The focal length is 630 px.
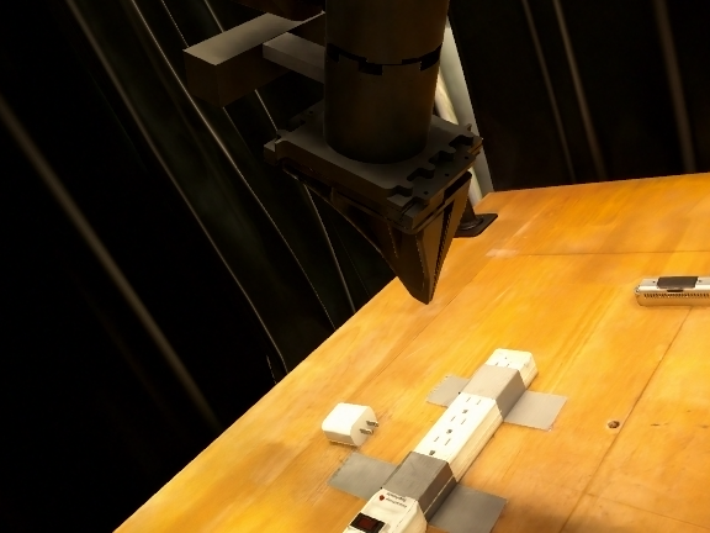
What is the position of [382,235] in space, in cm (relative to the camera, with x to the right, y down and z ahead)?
(1.6, -1.9, 37.5)

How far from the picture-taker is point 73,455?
2.403ft

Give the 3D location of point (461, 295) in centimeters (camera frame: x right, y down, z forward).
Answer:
(14.7, 4.0, 87.7)

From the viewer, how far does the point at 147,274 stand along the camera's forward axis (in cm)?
79.4

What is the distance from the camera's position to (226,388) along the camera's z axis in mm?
863

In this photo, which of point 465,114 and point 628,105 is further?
point 465,114

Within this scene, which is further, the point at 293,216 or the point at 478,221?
the point at 478,221

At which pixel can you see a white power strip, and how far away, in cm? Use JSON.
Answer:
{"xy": [471, 431], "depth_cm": 58.3}

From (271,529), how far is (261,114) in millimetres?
554

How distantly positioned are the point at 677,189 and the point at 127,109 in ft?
2.444

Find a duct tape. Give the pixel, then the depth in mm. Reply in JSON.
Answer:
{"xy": [452, 516], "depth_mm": 536}

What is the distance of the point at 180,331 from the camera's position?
82.6 cm

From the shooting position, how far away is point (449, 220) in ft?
1.149

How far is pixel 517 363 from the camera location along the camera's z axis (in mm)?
644

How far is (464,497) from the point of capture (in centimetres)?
54.9

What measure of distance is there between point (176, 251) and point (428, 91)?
1.759 ft

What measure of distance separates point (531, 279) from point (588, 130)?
0.334m

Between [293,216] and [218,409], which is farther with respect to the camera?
[293,216]

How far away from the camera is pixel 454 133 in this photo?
1.134 ft
